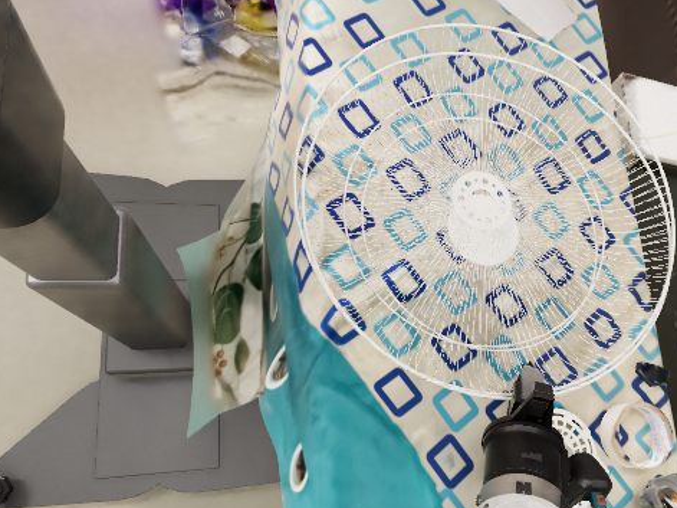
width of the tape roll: 3.5 inches
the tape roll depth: 25.5 inches
